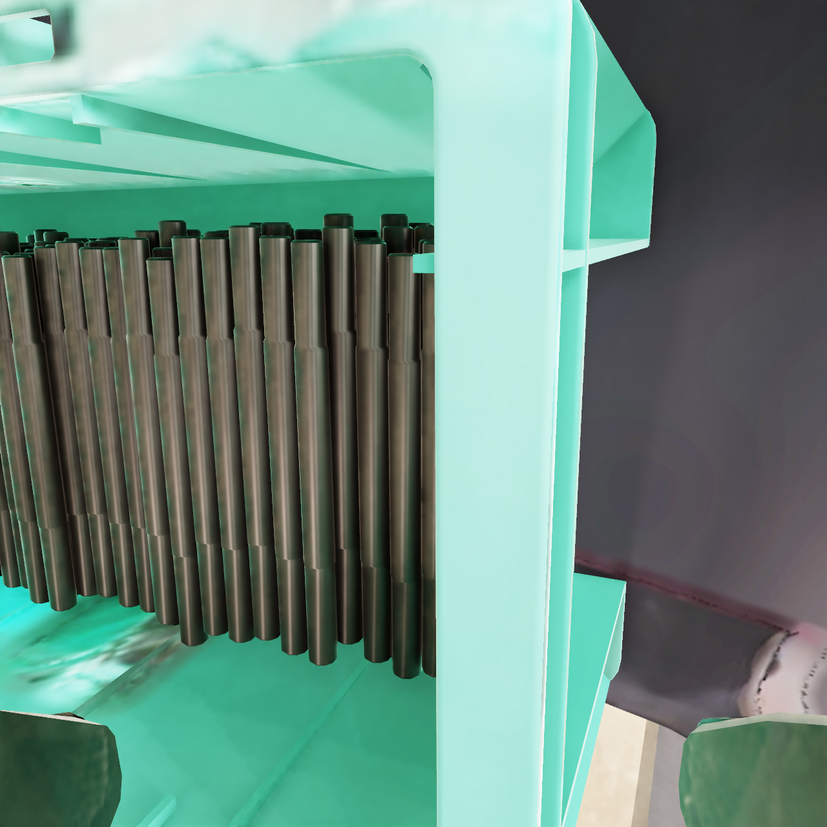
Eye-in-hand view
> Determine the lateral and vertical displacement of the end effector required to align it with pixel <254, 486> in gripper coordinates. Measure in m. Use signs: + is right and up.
-0.047, -0.036
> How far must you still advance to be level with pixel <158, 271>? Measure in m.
0.157
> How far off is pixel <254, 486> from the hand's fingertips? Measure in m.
0.151
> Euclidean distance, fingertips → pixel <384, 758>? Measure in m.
0.142
